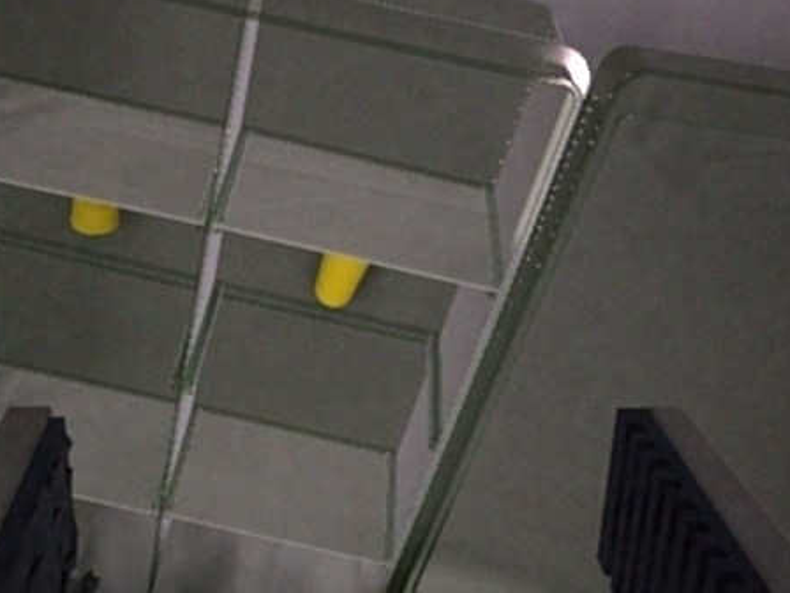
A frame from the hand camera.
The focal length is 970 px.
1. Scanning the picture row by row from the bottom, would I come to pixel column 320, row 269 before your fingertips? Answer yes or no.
no
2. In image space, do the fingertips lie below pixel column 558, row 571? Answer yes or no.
no
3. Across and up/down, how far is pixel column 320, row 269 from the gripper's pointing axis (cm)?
right by 0.1 / down by 1.8
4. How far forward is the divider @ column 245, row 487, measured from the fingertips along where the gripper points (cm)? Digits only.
11.8
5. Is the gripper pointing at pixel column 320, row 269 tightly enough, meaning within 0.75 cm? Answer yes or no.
no
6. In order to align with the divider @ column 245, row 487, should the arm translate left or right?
left
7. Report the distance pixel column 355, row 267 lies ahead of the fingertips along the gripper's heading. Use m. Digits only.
0.111
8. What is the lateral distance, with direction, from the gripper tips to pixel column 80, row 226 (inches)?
left by 2.4
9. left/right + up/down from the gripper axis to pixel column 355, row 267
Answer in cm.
right by 0.9 / down by 1.4
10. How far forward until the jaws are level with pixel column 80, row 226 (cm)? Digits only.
11.9
